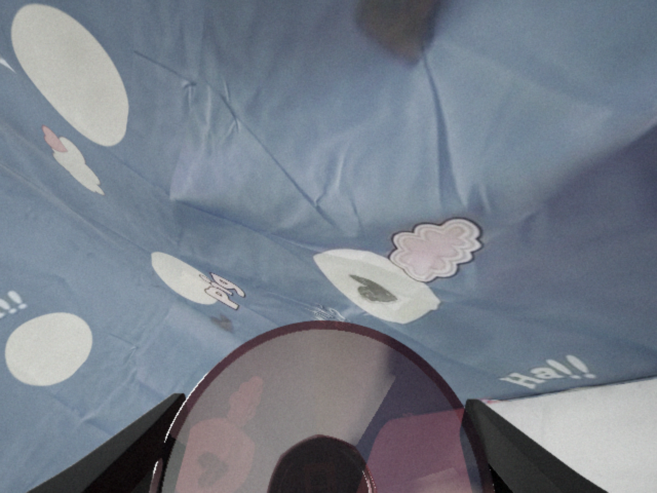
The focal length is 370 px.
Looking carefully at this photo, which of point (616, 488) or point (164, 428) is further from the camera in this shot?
point (616, 488)

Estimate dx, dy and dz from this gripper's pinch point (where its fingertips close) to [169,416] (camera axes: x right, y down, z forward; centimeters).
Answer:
(-3.7, -0.5, -1.3)

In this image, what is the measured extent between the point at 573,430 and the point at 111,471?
0.438 meters

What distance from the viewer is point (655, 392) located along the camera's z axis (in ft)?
1.055

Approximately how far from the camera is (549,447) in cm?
38.0

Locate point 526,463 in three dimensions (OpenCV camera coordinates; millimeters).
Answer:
(38, 42, 71)

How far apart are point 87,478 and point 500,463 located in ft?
0.263

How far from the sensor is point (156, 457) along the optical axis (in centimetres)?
8.2

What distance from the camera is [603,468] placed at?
0.323m

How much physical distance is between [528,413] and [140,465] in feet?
1.543

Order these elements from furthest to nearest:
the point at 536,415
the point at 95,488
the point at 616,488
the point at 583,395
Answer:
the point at 536,415 > the point at 583,395 > the point at 616,488 > the point at 95,488

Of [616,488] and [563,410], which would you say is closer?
[616,488]

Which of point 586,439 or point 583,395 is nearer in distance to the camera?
point 586,439

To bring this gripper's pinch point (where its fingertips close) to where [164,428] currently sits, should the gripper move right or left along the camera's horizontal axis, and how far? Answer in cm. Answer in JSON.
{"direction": "left", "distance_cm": 3.7}

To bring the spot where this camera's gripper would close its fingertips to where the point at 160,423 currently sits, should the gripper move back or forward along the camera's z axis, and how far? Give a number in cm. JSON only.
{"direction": "back", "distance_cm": 1.8}

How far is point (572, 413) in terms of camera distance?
0.380 m

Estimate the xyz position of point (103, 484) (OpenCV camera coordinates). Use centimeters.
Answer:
(-3.9, 4.1, 6.3)

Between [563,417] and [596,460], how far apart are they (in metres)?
0.057

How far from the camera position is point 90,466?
6.5 cm

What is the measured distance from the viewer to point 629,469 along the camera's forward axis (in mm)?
304

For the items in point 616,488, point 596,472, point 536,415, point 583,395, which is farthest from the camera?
point 536,415

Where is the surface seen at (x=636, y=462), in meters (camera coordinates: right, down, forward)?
(0.253, 0.177, 0.303)

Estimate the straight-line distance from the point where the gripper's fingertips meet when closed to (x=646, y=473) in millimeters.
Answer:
344

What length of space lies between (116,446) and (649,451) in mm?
399

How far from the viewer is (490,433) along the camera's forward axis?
8.5 centimetres

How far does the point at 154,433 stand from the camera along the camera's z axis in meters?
0.080
